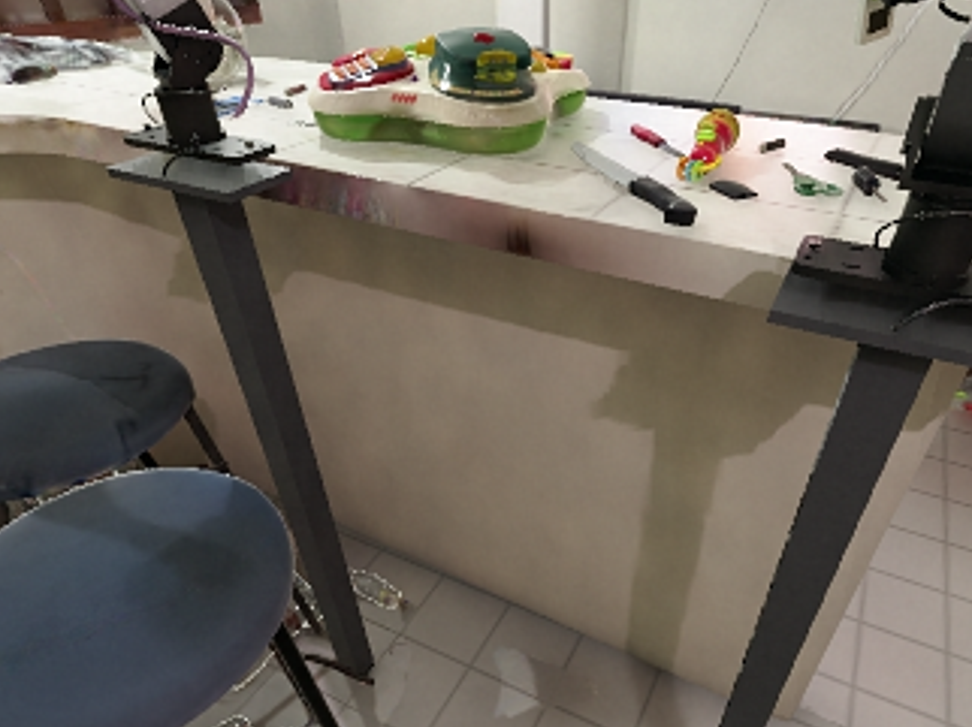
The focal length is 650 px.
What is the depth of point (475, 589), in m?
1.75
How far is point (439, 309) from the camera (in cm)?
124.1
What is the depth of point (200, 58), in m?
0.74
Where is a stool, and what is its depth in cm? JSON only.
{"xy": [79, 647], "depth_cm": 69.2}
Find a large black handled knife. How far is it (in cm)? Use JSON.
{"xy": [680, 209], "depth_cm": 72.3}
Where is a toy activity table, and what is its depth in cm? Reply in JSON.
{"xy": [496, 73], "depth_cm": 90.2}
